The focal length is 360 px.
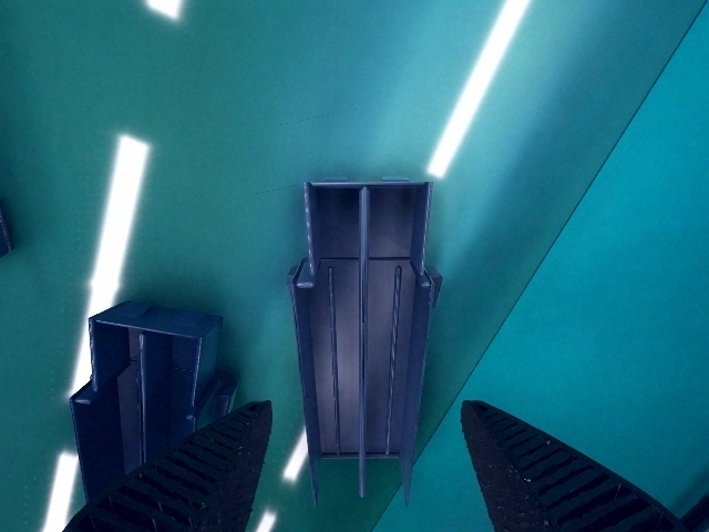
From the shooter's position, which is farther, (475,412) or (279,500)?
(279,500)

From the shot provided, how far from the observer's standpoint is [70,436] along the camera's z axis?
17.1 centimetres

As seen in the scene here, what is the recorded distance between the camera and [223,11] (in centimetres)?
11.2

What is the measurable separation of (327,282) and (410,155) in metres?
0.056

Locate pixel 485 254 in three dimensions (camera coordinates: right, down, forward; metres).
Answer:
(0.051, -0.005, 0.139)

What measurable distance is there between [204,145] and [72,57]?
4.7 centimetres

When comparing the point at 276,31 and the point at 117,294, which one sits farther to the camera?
the point at 117,294

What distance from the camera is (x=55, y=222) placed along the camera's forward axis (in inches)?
5.31

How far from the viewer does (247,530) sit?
0.194 m

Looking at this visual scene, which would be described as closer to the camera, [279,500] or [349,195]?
[349,195]

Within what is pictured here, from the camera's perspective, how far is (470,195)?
0.431 ft

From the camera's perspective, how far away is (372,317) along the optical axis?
14.6 cm

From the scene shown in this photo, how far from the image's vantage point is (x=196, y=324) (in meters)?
0.133

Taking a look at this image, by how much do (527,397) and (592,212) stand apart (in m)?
0.085

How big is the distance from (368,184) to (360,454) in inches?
4.19

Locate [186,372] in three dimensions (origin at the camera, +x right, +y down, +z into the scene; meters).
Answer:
(-0.072, 0.046, 0.155)

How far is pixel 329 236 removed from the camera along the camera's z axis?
0.134m
